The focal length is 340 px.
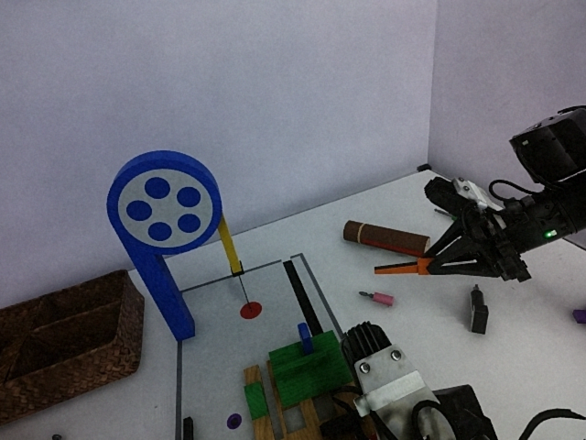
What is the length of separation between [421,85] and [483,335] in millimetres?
631

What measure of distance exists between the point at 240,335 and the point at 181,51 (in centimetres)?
52.3

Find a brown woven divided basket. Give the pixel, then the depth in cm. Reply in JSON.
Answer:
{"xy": [44, 373], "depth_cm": 48.3}

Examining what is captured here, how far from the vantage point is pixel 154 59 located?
2.048 ft

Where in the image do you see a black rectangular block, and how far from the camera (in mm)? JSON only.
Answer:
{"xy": [480, 307], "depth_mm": 485}

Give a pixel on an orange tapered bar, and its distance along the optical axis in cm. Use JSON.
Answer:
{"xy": [415, 266], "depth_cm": 45.1}

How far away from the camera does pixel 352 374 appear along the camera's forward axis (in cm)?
24.5

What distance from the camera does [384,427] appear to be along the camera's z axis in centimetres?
20.6

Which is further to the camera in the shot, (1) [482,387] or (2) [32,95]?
(2) [32,95]

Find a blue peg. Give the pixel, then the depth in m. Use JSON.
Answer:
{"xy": [306, 334], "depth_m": 0.369}

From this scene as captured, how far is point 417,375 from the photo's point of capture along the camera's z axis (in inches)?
8.94

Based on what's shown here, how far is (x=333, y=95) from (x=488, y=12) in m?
0.339

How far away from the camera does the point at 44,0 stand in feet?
1.761

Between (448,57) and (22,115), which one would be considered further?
(448,57)

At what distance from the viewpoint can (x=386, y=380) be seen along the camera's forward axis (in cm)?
22.6

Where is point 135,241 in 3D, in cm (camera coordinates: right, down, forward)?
(-18.1, 2.5, 38.9)

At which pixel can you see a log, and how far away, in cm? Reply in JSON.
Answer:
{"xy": [404, 241], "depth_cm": 64.2}

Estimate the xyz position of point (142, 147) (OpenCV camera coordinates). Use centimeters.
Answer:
(-30.8, -14.9, 68.7)

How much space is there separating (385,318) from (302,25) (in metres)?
0.592

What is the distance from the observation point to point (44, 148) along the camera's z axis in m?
0.630

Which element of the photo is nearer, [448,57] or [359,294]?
[359,294]

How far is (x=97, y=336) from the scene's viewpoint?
1.956ft
